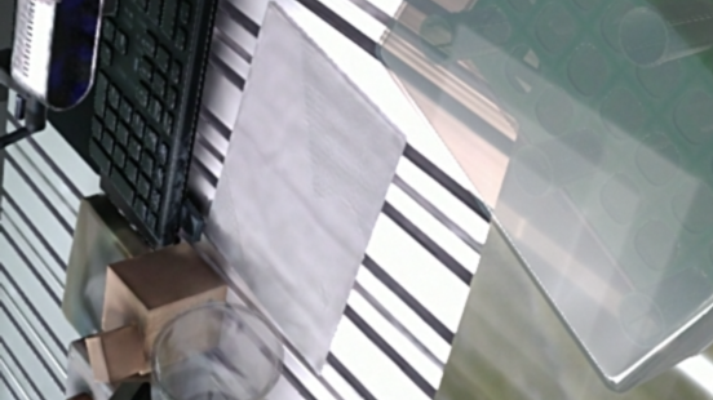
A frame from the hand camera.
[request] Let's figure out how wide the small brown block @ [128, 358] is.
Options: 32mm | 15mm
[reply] 32mm
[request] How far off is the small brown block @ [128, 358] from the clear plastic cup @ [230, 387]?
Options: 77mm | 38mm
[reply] 77mm
